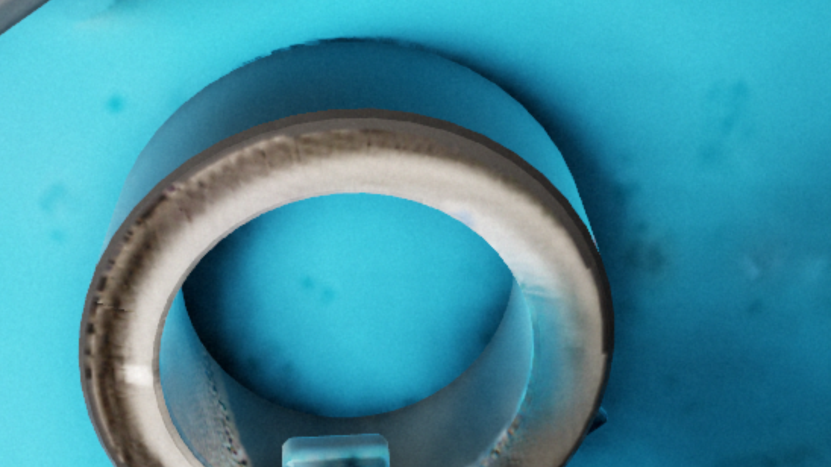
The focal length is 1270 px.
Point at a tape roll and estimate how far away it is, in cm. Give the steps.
Position in the image: (173, 202)
Opposite edges: (85, 299), (610, 290)
Size in pixels = sqrt((610 - 85)^2 + (299 - 290)^2) = 525 px
Actual size ≈ 4.8 cm
Distance = focal length * actual size / size in pixels = 1270 * 4.8 / 525 = 11.6 cm
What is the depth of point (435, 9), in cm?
12.4
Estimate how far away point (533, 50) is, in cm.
12.7
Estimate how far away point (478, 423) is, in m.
0.133
